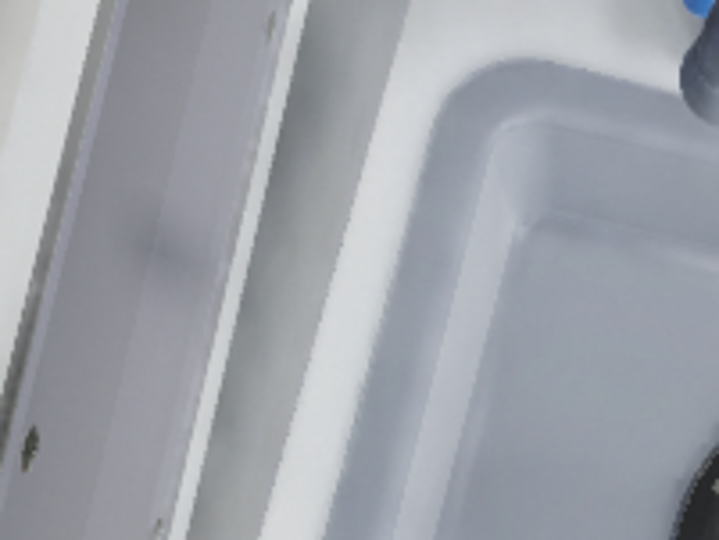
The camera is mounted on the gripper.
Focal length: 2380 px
**Question:** Checking: how far is the spot at (706, 173) from my camera right now? [centimeters] Return JSON.
**Answer:** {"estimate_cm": 61.3}

**Question:** Let me know the depth of the spot at (659, 405). [centimeters] Return JSON.
**Answer:** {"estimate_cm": 66.4}

**Question:** Tell me the distance from the viewpoint to the spot at (566, 219). [centimeters] Return JSON.
**Answer:** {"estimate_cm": 67.6}

